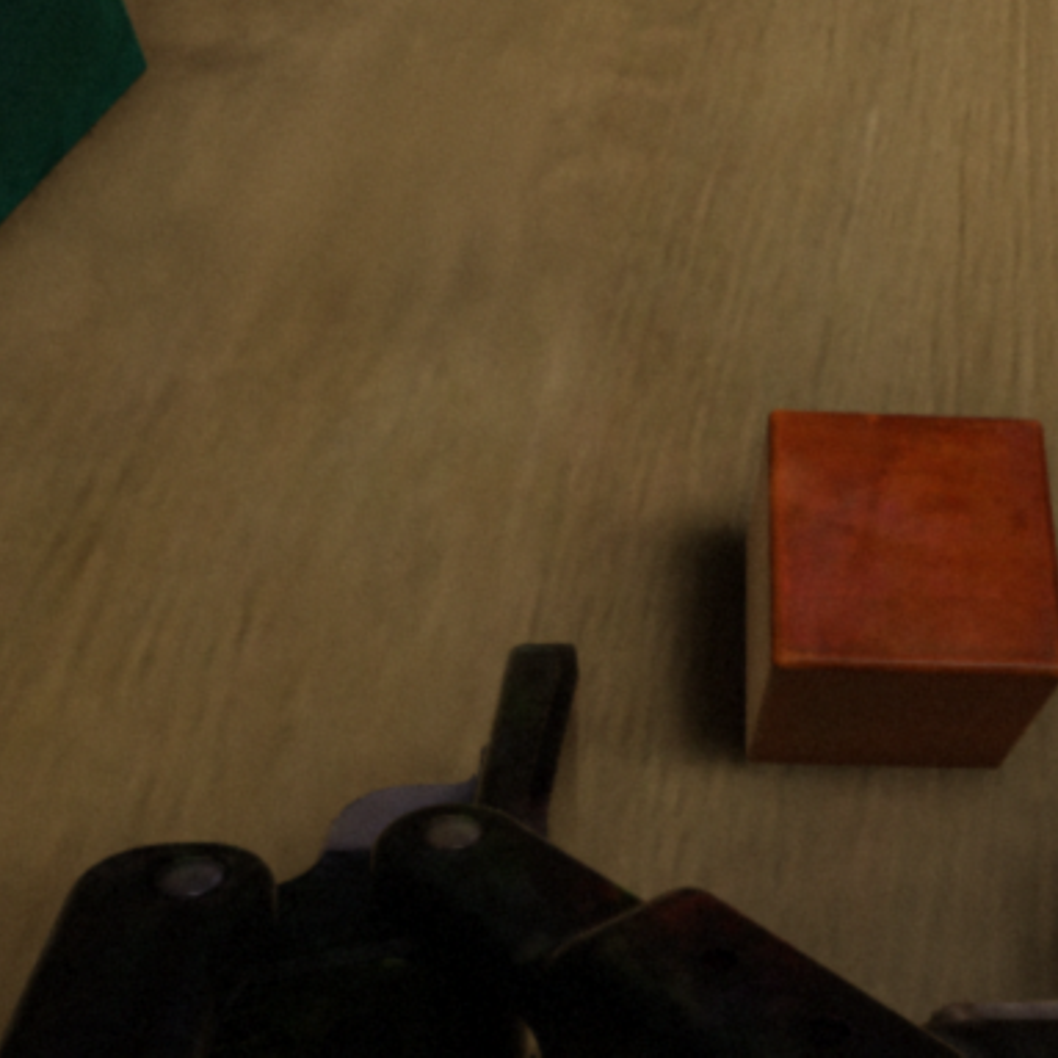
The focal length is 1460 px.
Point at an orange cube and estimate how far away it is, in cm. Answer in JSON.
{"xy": [954, 631], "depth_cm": 18.8}
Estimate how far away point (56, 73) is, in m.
0.25
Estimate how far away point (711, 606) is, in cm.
23.1
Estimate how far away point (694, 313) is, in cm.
25.8
